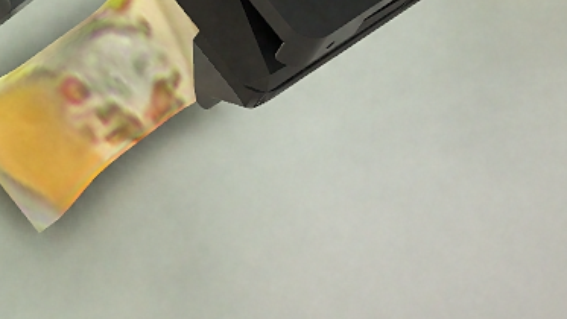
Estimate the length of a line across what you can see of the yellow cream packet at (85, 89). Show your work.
Physical span ≈ 3.5 cm
Endpoints: (50, 44), (131, 147)
Span in the image = √((131 − 50)² + (147 − 44)²) = 131 px
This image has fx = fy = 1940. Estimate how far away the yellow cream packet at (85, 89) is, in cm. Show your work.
Depth = focal length × physical span ÷ span in the image = 1940 × 3.5 ÷ 131 = 51.8 cm
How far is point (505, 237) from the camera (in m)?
0.52
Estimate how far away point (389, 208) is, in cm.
51.5
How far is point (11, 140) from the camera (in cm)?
50.0
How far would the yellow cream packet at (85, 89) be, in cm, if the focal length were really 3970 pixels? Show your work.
Depth = focal length × physical span ÷ span in the image = 3970 × 3.5 ÷ 131 = 106.1 cm
